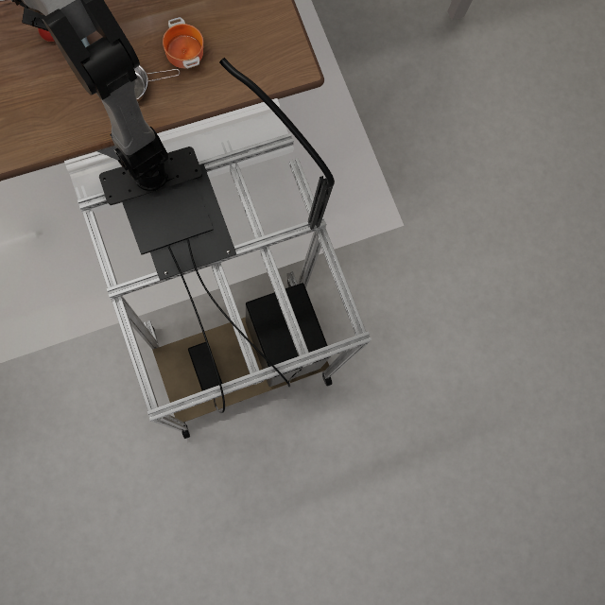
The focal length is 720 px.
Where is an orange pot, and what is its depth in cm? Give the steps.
Position in the image: (185, 36)
Endpoints: (182, 18), (182, 67)
Size in pixels = 67 - 18 = 49 px
Physical size ≈ 10.2 cm
Depth = focal length · physical size / size in pixels = 720 · 10.2 / 49 = 149.9 cm
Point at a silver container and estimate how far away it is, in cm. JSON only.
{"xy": [139, 90], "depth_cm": 153.3}
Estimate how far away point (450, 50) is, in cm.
242.4
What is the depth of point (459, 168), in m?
2.338
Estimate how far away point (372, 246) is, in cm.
226.0
